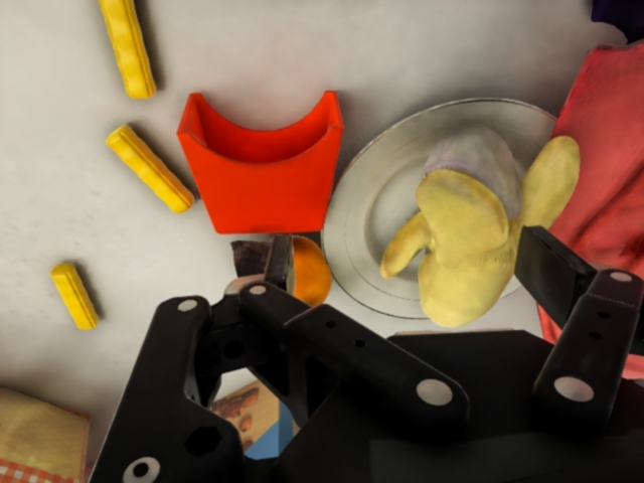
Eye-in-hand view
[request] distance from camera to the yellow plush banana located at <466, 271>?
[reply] 21.6 cm
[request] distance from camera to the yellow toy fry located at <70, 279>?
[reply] 26.2 cm
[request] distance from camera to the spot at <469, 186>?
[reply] 18.4 cm
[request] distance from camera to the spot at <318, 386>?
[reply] 10.2 cm
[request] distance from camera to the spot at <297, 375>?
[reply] 10.1 cm
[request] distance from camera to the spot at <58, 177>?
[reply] 23.0 cm
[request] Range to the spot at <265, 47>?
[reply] 19.7 cm
